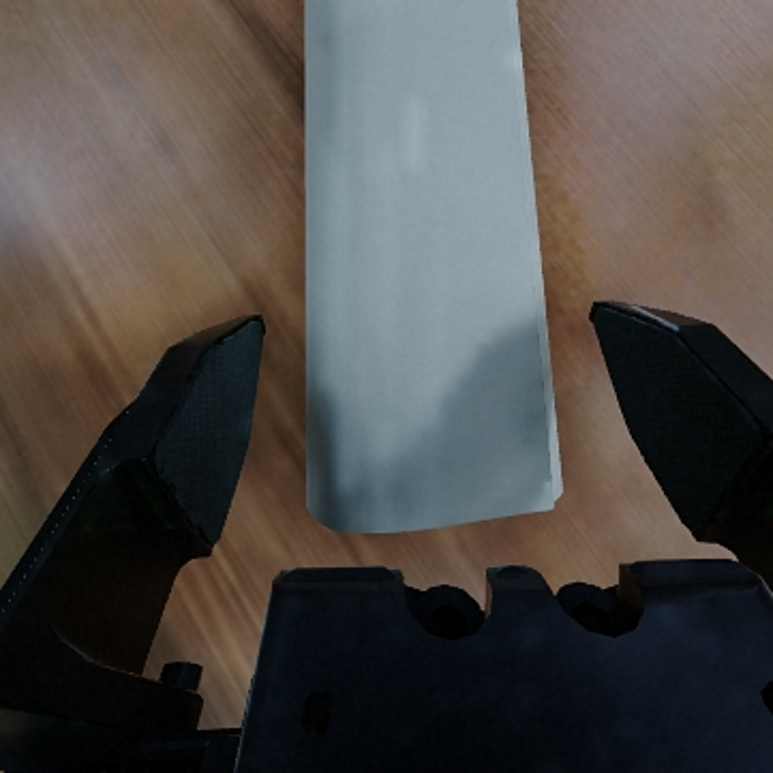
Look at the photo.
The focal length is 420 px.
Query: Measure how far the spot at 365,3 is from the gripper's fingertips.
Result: 7.7 cm
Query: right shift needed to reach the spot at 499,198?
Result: yep
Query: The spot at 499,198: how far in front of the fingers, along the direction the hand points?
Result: 1.5 cm
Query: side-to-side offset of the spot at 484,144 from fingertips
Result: 1.4 cm to the right
